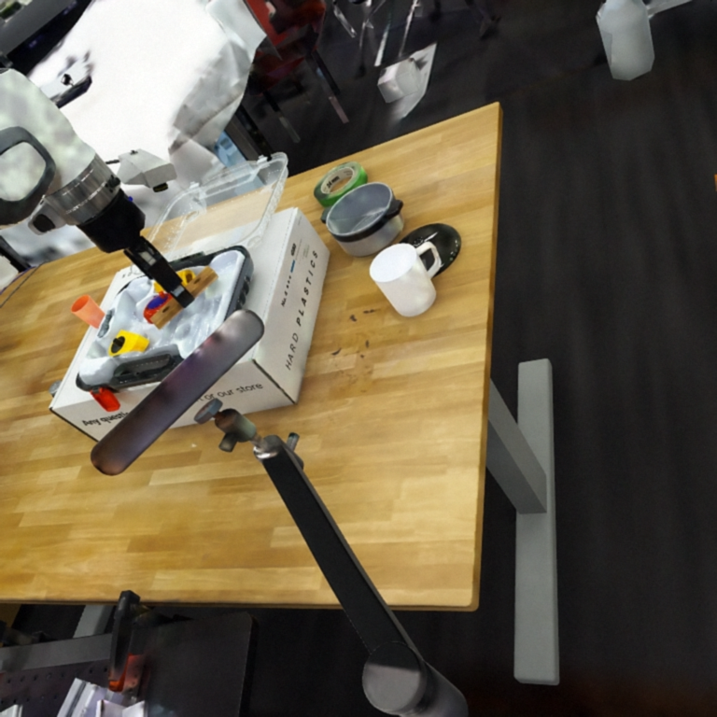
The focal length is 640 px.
**Which sits closer to the camera, the gray pot at (352, 222) or the block at (195, 286), in this frame? Use a full sentence.**
Depth-wise, of the gray pot at (352, 222) and the block at (195, 286), the nearer is the block.

**Need depth of the orange cup at (83, 309) from the camera. I need it in cm. Use a full sentence.**
Looking through the camera, the orange cup at (83, 309) is about 110.6 centimeters away.

**How far are the block at (195, 286) and the white cup at (414, 287) from each other? I need it in cm. Use a full sentence.**
From the block at (195, 286) to the white cup at (414, 287) it is 31.5 centimeters.

**Depth check: is the spot at pixel (537, 577) in front of the white cup at (414, 287) from the camera's point of view? (Y/N)**
N

**how far away is the orange cup at (83, 309) from the gray pot at (352, 222)
I need it in cm. Use a full sentence.**
The gray pot at (352, 222) and the orange cup at (83, 309) sit about 49.2 centimeters from each other.

**Q: distance between the spot at pixel (442, 319) and the spot at pixel (422, 494)? I need it in cm. Use a full sentence.**
The segment joining the spot at pixel (442, 319) and the spot at pixel (422, 494) has a length of 26.9 centimeters.

